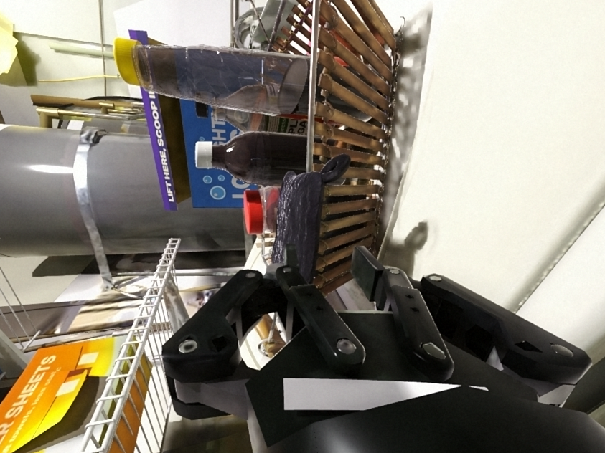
1. Relative to where the hand is now, is the clear bottle seen at 289,89 left or right?
Left.
2. Operator check: the point at 446,132 left or right of TCP?
Right.
3. How far is the brown slatted basket seen at 328,40 from where the picture was taken?
0.177 m.
4. wrist cam: the brown slatted basket seen at 328,40 above or below the jaws' center line, how far
Up 0.146 m.
5. How close are the fingertips to the black pot holder seen at 308,203, distance-wise?
0.040 m.
